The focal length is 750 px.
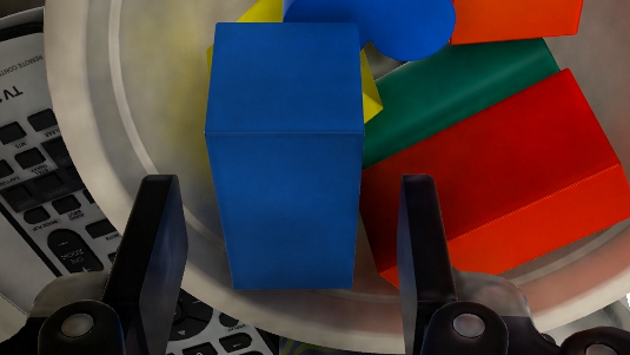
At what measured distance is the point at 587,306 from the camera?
18.9 cm

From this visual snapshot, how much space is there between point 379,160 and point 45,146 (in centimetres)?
9.1

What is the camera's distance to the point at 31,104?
0.20 meters

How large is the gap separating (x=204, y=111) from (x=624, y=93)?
0.11 meters

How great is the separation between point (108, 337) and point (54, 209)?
0.12m

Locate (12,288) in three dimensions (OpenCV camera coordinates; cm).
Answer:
(-10.7, 3.9, 26.9)

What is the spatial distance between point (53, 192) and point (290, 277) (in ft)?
0.27

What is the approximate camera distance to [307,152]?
0.459 ft

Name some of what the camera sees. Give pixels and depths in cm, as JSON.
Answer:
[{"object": "blue block", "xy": [273, 140], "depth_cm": 13.7}]

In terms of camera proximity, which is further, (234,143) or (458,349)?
(234,143)

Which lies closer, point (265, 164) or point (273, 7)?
point (265, 164)

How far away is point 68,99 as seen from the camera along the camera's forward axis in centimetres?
15.4

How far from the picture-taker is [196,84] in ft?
0.65

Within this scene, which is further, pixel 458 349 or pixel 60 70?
pixel 60 70

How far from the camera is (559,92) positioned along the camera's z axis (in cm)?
17.3

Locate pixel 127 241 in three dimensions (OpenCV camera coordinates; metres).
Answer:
(-0.033, 0.011, 0.133)

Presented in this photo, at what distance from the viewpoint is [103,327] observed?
0.370ft

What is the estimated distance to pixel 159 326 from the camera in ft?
0.45
